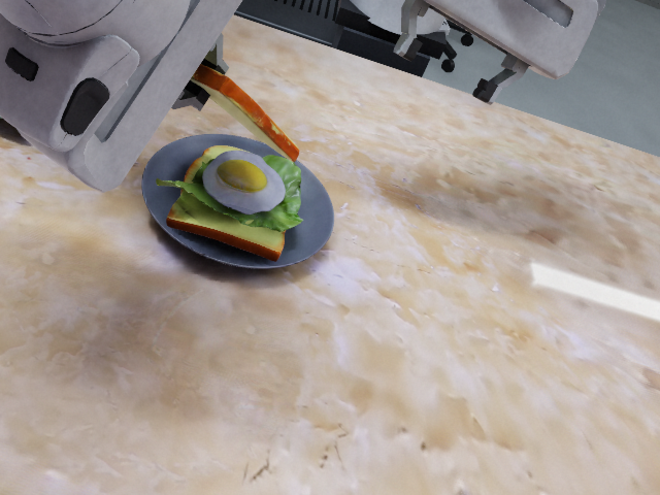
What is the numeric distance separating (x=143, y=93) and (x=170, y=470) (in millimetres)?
236

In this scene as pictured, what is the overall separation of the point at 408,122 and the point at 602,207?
0.877ft

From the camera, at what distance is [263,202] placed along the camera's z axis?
0.55m

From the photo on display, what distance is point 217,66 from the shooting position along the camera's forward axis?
435 millimetres

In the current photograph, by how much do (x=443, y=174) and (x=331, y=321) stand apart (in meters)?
0.29

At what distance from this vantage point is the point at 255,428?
435mm

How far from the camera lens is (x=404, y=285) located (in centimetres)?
58.8

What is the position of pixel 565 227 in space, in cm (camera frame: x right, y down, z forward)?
(27.6, -2.4, 74.7)

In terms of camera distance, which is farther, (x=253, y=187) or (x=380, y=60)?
(x=380, y=60)

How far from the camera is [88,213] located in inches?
20.55

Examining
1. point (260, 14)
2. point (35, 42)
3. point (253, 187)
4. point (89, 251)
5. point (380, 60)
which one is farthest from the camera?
point (260, 14)

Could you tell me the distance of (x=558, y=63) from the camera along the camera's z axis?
0.57 meters

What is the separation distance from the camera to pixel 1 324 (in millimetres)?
426

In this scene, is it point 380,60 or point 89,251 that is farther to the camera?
point 380,60

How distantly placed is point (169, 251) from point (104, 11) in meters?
0.27

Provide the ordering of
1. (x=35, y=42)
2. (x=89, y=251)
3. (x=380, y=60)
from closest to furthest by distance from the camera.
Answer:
(x=35, y=42) < (x=89, y=251) < (x=380, y=60)

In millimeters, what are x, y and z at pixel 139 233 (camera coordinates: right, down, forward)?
(-161, -12, 525)

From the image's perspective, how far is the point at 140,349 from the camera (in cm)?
44.9

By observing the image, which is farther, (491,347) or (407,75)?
(407,75)

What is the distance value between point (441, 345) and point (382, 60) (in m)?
0.56

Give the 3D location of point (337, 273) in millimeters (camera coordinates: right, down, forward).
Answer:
(7, 24, 569)

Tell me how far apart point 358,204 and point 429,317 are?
0.483 ft

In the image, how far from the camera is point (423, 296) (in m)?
0.58
